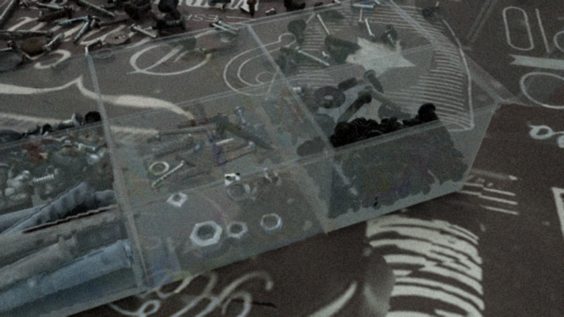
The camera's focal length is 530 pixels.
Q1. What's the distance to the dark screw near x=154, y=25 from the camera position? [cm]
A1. 28.2

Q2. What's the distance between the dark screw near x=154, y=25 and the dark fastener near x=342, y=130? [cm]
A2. 14.1

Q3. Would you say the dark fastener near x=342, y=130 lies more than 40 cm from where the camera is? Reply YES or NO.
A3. NO

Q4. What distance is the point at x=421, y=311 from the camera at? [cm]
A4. 16.3

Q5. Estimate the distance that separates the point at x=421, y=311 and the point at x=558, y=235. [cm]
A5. 6.0

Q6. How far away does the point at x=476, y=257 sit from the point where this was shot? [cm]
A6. 17.7

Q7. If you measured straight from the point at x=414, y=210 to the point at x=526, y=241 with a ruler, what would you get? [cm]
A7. 3.8

